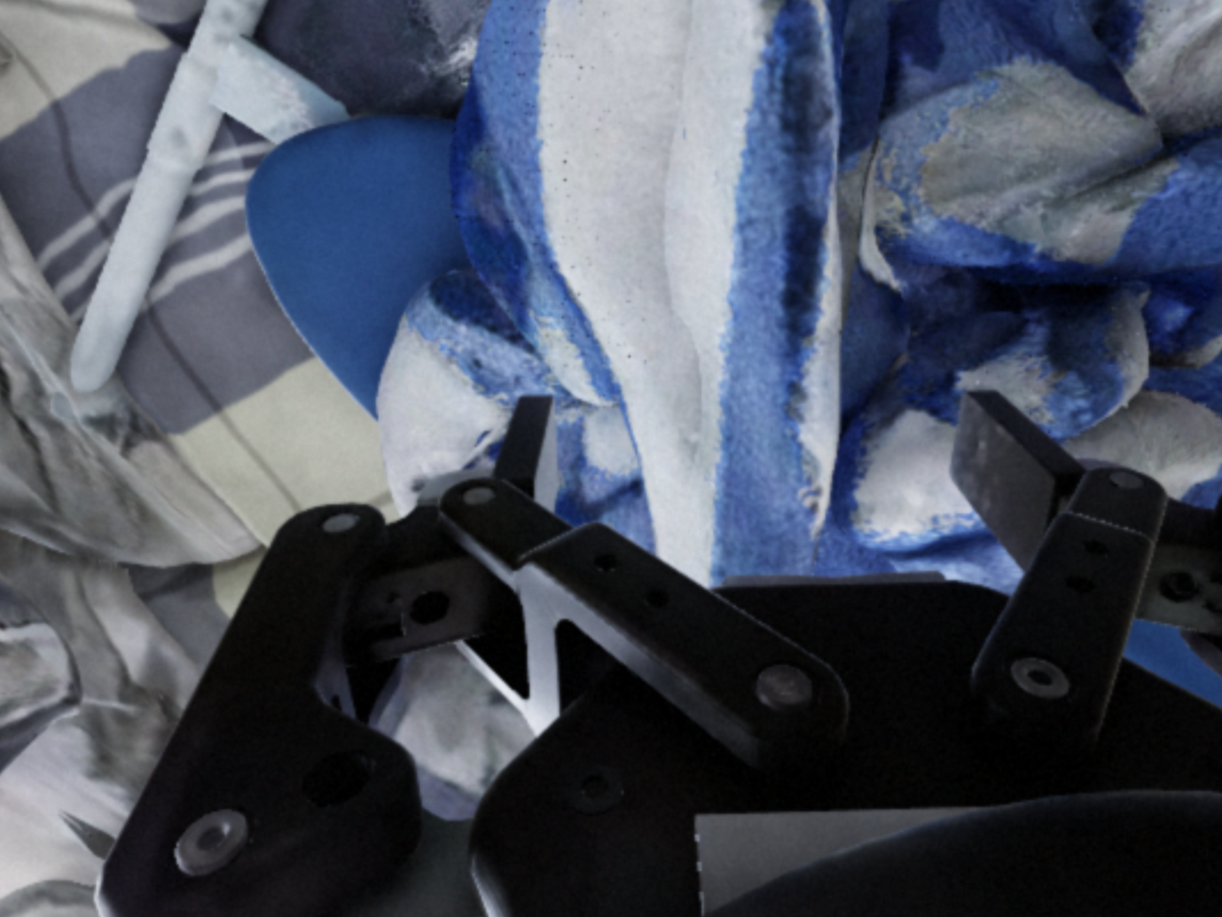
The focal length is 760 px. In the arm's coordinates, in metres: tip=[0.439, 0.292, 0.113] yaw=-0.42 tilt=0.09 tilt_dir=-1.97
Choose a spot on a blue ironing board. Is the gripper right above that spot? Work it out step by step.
Blue ironing board: pixel (358, 216)
Going straight down, the gripper lands at: (723, 315)
Offset right in the picture ≈ -0.144 m
Offset up in the picture ≈ -0.008 m, after correcting for the viewing angle (in raw pixels, the point is above the landing spot)
Picture right, in the arm's axes = (cos(yaw), sin(yaw)) = (cos(-0.42), sin(-0.42)) = (0.913, -0.408)
Picture up, in the arm's axes = (-sin(yaw), cos(yaw)) = (0.408, 0.913)
Move = offset right * picture right + offset up * picture up = -0.144 * (0.913, -0.408) + (-0.008) * (0.408, 0.913) = (-0.135, 0.051) m
Goal = tip + move = (0.439, 0.292) + (-0.135, 0.051) = (0.304, 0.343) m
Length of the move = sqrt((-0.135)^2 + 0.051^2) = 0.144 m
Lined up (within 0.02 m)? 0.144 >= 0.02, so no
